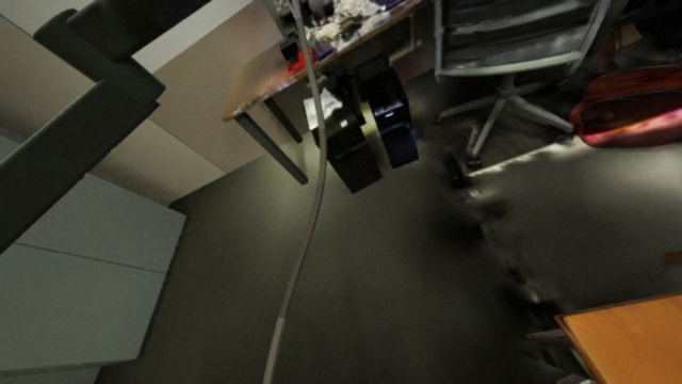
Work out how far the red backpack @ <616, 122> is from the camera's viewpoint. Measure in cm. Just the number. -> 84.6
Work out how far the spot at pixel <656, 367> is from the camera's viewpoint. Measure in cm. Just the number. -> 18.6
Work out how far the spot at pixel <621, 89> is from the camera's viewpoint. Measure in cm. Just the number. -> 92.4
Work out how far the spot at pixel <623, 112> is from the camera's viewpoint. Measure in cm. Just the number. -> 83.7
